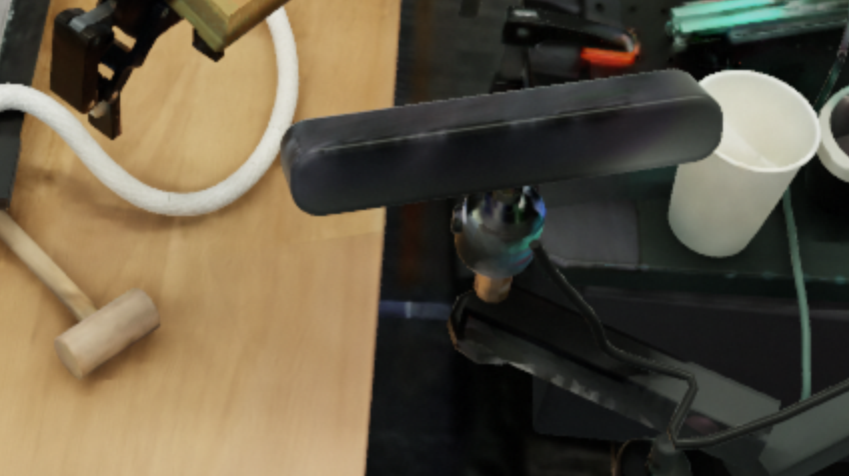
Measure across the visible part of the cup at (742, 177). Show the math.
Actual size ≈ 13.0 cm
Endpoints: (723, 255), (769, 76)
Size in pixels = √((769 - 723)² + (255 - 76)²) = 185 px
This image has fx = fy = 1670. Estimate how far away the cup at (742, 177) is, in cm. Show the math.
Distance = focal length · actual size / size in pixels = 1670 · 13.0 / 185 = 117.4 cm
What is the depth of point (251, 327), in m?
1.09
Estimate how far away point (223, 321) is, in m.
1.09
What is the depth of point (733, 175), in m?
1.09
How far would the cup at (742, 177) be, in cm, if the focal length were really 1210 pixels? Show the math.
Distance = focal length · actual size / size in pixels = 1210 · 13.0 / 185 = 85.0 cm
